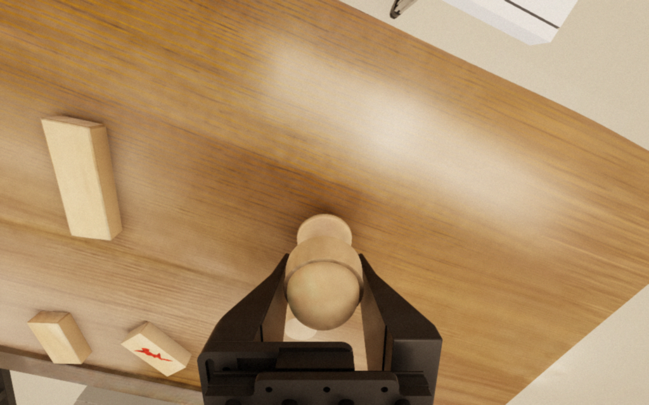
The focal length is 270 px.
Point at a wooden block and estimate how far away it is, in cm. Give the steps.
Pixel: (149, 339)
Endpoints: (131, 330), (184, 368)
Apparent span = √((184 − 131)² + (368 − 330)²) = 65 px
Actual span ≈ 6.7 cm
Distance from the camera = focal length × actual span / apparent span = 270 × 6.7 / 65 = 27.8 cm
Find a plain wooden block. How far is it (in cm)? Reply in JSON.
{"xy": [46, 326], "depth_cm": 25.6}
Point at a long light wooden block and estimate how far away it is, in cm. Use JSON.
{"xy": [82, 141], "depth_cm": 17.8}
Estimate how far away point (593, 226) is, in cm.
22.3
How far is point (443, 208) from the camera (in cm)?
21.6
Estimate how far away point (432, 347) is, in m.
0.109
